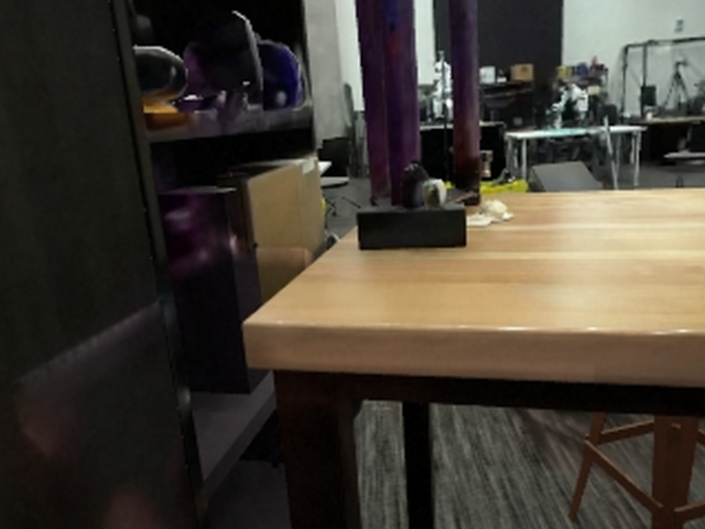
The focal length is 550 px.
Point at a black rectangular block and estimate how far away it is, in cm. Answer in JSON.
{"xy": [396, 222], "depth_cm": 58.0}
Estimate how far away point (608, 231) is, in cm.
61.4
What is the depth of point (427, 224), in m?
0.577
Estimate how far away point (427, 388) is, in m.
0.427
